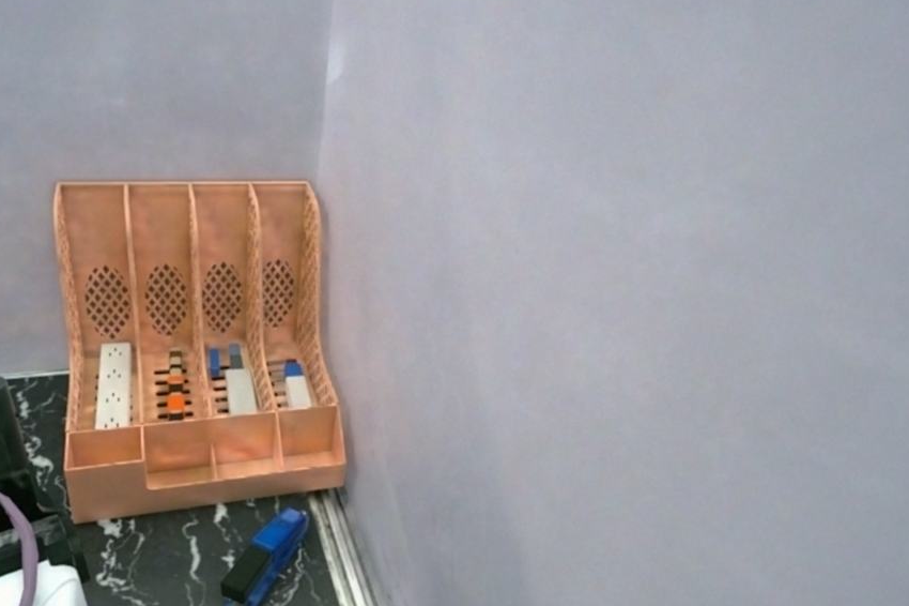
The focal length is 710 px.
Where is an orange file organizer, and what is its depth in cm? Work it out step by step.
Location: (119, 220)
Endpoints: (175, 182), (209, 504)
Size in pixels = sqrt((209 - 175)^2 + (504 - 182)^2) = 324 px
True size ≈ 42.5 cm
Distance from the camera = focal length * true size / size in pixels = 710 * 42.5 / 324 = 93.1 cm
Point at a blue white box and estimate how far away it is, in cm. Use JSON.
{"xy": [291, 374], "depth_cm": 105.2}
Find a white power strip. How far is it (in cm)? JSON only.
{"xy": [110, 400], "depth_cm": 95.4}
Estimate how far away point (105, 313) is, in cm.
102.3
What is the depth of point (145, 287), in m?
1.02
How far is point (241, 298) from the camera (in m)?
1.08
